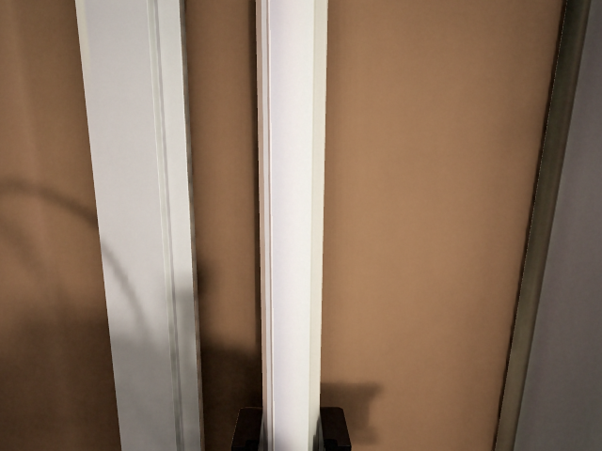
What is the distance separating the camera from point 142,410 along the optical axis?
0.13m

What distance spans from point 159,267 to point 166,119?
1.65 inches

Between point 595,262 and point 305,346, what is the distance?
0.09 meters

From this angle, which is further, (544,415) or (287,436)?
(544,415)

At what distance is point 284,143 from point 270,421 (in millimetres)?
73

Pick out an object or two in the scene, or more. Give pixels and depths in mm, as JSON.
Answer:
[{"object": "white profile", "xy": [120, 111], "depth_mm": 106}]

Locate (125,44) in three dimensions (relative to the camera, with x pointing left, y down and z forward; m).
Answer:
(0.046, -0.048, 0.101)

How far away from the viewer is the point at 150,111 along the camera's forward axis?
10.2cm

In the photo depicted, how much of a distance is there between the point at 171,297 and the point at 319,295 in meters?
0.04

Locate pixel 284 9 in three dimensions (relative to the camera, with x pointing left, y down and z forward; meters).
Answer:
(0.004, -0.045, 0.080)

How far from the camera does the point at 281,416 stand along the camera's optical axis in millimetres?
101

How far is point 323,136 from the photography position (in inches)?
4.18

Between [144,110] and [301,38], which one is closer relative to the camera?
[301,38]

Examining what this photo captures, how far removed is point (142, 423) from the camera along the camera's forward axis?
0.13 meters

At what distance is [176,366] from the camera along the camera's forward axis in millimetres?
120

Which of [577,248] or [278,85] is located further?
[577,248]

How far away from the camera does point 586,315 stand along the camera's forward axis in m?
0.12

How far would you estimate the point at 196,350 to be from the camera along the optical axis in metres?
0.12
